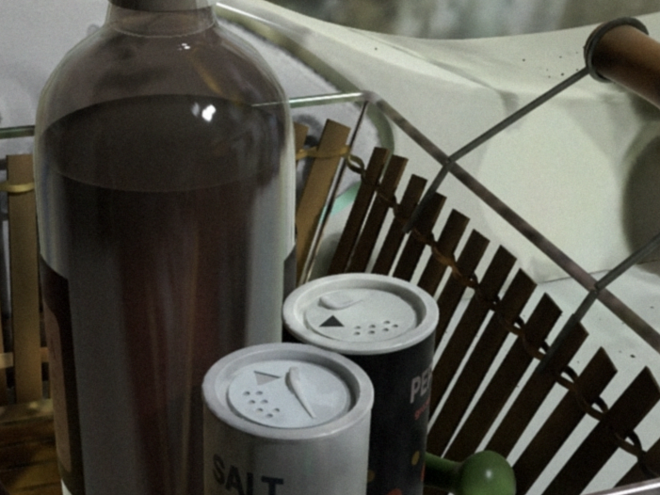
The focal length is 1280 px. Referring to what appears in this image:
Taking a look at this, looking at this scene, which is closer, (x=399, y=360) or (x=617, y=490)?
(x=617, y=490)

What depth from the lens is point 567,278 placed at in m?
0.57

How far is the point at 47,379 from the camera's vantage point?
488 millimetres

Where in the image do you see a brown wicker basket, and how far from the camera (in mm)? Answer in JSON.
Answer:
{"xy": [651, 71], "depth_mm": 408}

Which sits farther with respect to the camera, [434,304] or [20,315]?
[20,315]

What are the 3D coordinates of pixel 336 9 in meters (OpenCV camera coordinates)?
(0.005, -0.163, 0.876)

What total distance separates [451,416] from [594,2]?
641 mm

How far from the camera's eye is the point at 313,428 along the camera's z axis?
0.30 m

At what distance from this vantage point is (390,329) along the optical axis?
337 mm

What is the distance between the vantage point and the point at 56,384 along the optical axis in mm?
355

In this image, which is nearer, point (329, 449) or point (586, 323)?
point (329, 449)

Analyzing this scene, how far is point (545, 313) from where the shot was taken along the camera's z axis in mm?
376

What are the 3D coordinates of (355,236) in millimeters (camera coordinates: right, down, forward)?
(9, -4, 479)

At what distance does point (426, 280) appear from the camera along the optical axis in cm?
43.3

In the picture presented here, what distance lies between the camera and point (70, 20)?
48.9 cm

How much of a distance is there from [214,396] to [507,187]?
0.939 ft

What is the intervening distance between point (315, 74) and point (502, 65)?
126mm

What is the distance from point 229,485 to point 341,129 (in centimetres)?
22.3
